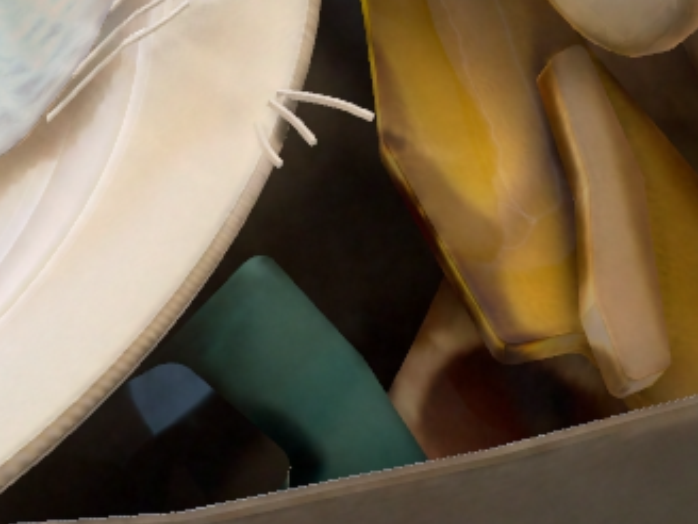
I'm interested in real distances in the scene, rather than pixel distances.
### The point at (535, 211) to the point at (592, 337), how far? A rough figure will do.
That's roughly 1 inch.

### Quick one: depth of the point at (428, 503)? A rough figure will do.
I'd say 21 inches.

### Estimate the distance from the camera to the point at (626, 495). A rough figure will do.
Roughly 22 inches.

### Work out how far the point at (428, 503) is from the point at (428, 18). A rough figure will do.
It comes to 4 inches.

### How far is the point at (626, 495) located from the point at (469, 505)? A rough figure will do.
My estimate is 1 inch.

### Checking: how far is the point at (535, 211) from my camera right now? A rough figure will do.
Looks like 23 inches.

